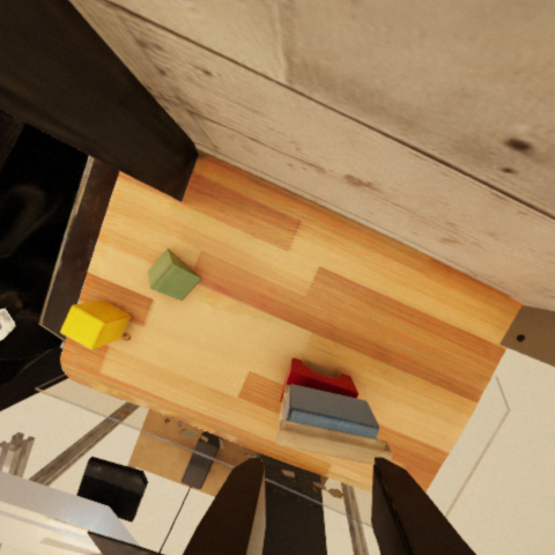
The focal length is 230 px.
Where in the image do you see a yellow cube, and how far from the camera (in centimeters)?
[109,322], 20.4 centimeters

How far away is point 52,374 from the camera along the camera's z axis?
16.48 inches

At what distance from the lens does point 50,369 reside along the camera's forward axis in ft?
1.355

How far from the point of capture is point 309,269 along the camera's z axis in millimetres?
206

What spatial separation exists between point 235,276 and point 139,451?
2.443 ft

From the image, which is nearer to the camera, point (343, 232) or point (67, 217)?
point (343, 232)

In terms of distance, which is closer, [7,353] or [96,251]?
[96,251]

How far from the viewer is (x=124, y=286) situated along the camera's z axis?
0.228m

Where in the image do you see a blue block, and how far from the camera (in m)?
(355,423), 0.131 m

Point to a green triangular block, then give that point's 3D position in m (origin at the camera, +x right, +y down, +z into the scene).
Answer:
(180, 283), at (-0.081, 0.008, 0.211)

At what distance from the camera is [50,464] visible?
0.357 meters

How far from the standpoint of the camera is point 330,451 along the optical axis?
12.4cm

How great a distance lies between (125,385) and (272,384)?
5.67 inches

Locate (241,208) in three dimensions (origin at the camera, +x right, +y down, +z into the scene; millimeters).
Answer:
(-28, -59, 211)

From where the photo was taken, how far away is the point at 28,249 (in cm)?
31.4

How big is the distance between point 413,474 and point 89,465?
1.093 ft

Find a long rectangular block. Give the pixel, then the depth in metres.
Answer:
(309, 442), 0.125 metres

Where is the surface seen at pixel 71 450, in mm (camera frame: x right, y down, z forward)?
(-322, 280, 384)

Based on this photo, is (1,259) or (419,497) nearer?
(419,497)

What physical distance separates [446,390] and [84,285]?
358 millimetres

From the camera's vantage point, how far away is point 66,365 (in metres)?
0.240
